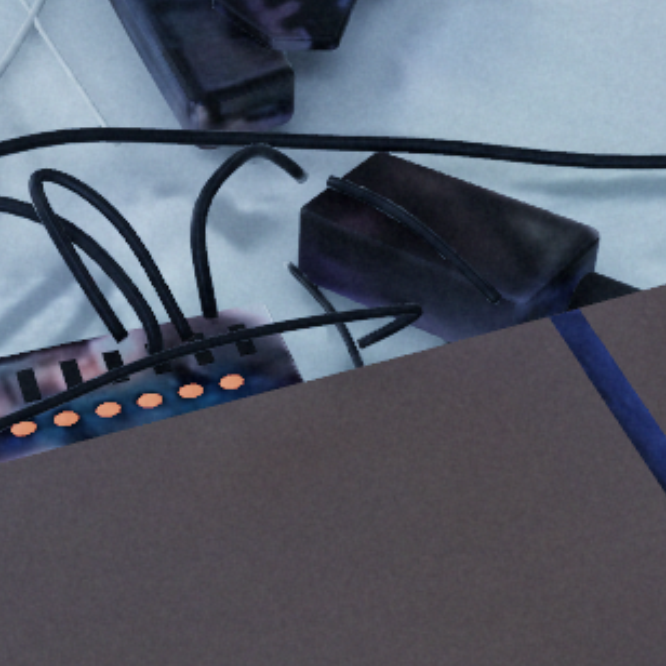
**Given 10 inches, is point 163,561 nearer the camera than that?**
no

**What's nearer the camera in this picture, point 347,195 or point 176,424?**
point 176,424

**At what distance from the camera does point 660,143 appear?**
32.5 inches

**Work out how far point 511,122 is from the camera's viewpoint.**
32.8 inches

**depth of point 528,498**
23.0 inches

